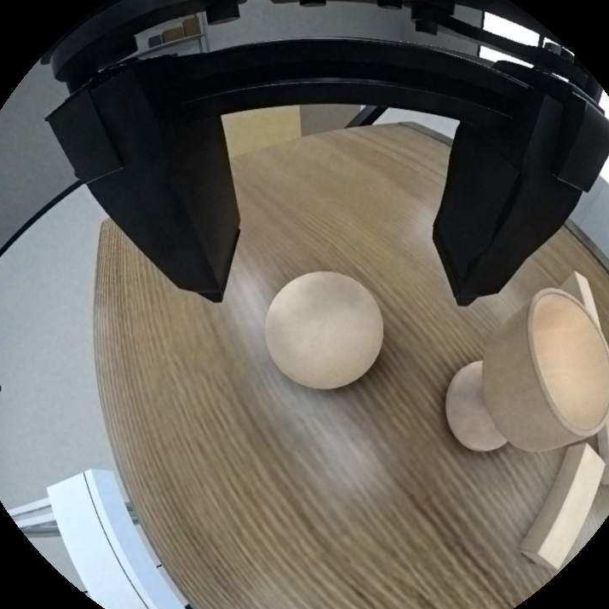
Operator: Looking at this photo, is the point at (x=303, y=356) or the point at (x=209, y=415) farther from where the picture was taken?
Robot: point at (x=209, y=415)
Operator: In this photo, does the wooden ball located at (x=341, y=336) lie less than 4.2 cm from the point the shot was taken from?
Robot: No
Operator: What is the depth value of the wooden goblet located at (x=560, y=396)? Answer in cm.
Robot: 5.3
